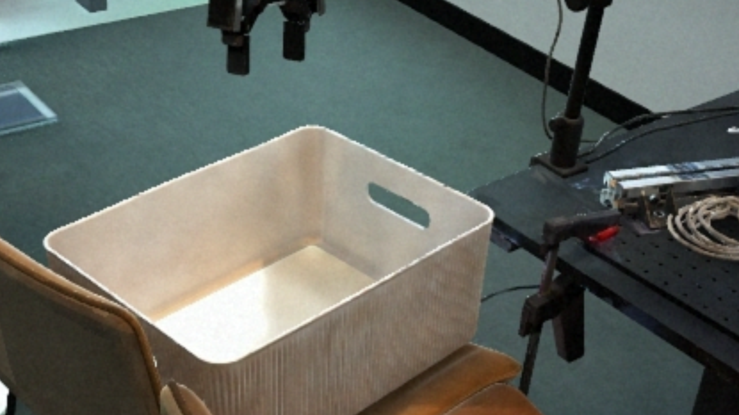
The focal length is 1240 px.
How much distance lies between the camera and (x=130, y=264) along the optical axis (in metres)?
1.31

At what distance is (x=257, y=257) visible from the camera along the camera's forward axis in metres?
1.46

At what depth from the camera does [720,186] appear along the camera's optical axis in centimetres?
145.0

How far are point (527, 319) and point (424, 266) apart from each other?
205 mm

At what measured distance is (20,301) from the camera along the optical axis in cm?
99.5

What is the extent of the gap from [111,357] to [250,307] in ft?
1.47

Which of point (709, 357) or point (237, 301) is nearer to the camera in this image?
point (709, 357)

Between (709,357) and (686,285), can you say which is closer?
(709,357)

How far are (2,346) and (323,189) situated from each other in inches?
19.32

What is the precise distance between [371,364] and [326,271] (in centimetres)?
25.7

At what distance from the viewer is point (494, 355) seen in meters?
1.32

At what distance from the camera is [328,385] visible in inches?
46.31

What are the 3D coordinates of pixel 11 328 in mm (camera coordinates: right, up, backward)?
(-306, -104, -1052)

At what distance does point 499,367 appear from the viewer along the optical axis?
130.3cm

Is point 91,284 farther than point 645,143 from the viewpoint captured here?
No

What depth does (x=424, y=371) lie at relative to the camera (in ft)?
4.28

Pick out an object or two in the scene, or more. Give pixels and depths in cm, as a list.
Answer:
- orange chair (22, 335): 104.1 cm

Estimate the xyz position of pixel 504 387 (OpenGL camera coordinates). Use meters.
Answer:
(0.139, -0.185, -1.281)
